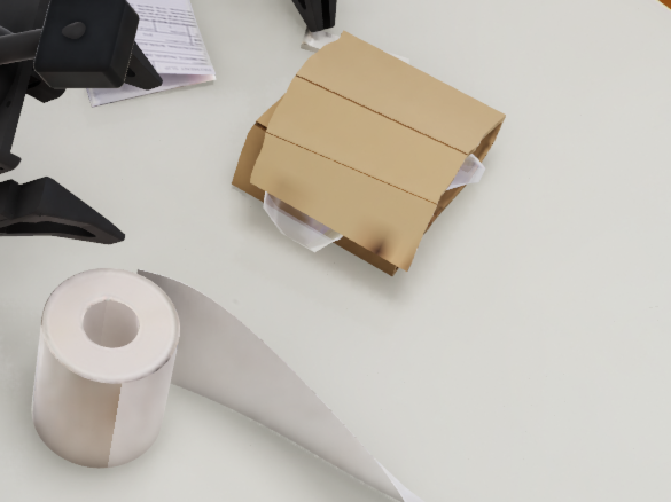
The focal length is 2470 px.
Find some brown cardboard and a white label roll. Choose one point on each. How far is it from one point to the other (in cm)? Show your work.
Brown cardboard: pixel (383, 143), depth ≈ 141.5 cm
White label roll: pixel (124, 337), depth ≈ 132.5 cm
Gap across the image ≈ 18.2 cm
Depth gap = 141.5 - 132.5 = 9.0 cm
Distance = sqrt(gap across the image^2 + depth gap^2) = sqrt(18.2^2 + 9.0^2) = 20.3 cm
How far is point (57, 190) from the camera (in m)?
1.250
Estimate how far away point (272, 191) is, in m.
1.416
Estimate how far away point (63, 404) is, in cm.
130.4
